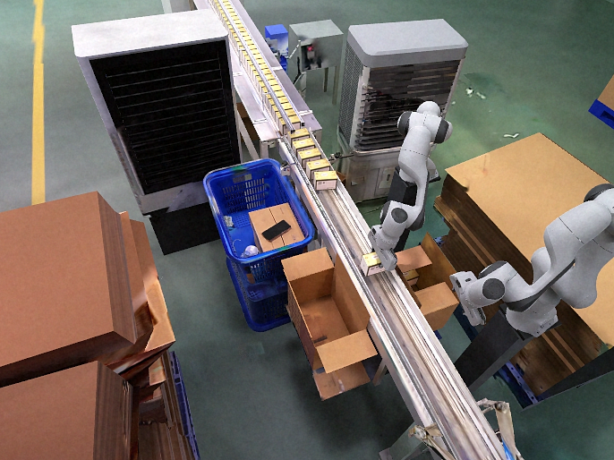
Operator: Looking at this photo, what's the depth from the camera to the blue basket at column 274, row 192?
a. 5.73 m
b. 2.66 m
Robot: b.
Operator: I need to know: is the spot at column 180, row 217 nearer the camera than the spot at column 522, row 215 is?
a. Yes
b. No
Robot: b.
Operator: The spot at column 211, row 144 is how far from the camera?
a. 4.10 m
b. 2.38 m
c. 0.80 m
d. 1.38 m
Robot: b.
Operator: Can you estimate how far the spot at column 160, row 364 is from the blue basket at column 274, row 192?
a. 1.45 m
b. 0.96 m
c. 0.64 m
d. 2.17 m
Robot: a.
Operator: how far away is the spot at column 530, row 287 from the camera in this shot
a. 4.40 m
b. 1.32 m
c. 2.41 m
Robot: b.
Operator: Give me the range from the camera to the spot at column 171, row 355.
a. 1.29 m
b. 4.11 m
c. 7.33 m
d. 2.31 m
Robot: d.
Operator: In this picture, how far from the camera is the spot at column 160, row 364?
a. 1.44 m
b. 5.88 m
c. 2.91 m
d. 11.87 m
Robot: a.
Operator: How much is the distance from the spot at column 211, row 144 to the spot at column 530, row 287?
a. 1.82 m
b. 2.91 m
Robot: a.
